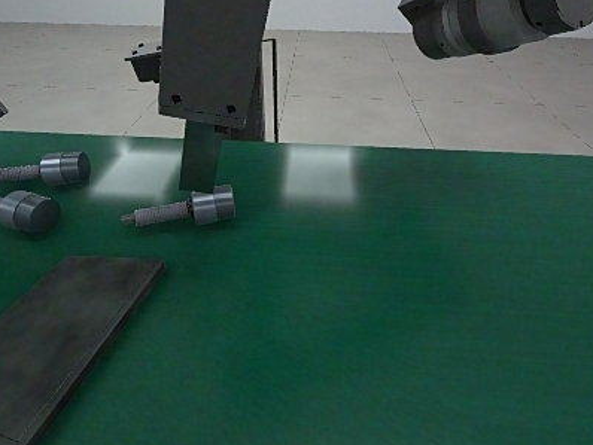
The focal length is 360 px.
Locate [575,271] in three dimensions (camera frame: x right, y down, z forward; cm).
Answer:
(21.9, 3.2, 29.9)

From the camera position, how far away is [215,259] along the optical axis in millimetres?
302

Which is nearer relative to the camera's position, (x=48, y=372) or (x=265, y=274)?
(x=48, y=372)

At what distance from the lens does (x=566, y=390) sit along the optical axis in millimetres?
238

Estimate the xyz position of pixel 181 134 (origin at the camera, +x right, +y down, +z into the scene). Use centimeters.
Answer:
(-61.2, -49.2, 183.9)

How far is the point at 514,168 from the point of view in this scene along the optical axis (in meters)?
0.396

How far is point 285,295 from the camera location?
0.280 m

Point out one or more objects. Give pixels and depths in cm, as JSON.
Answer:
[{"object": "grey metal cylinder", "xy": [212, 213], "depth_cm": 31.1}, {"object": "dark grey rectangular slab", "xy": [39, 368], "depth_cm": 23.1}]

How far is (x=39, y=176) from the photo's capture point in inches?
13.93

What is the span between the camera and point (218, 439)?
21.9cm

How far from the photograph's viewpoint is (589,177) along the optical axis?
1.266 feet

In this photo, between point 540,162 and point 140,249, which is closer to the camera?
point 140,249

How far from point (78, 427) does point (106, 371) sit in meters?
0.029

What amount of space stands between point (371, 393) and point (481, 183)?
0.816 feet

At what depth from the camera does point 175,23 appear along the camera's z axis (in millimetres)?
142

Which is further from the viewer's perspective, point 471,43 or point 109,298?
point 471,43

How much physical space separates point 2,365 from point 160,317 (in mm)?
87

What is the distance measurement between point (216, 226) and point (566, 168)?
38.2 cm
